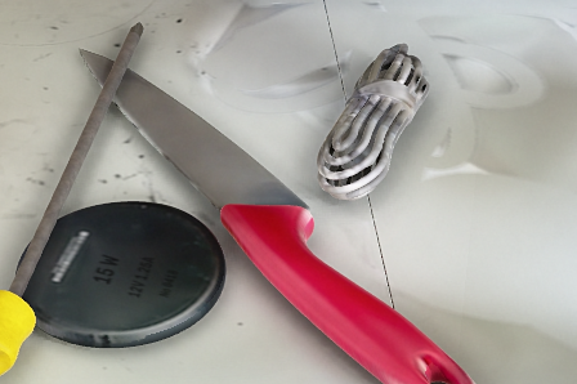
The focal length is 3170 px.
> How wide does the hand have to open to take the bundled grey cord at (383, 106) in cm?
3 cm
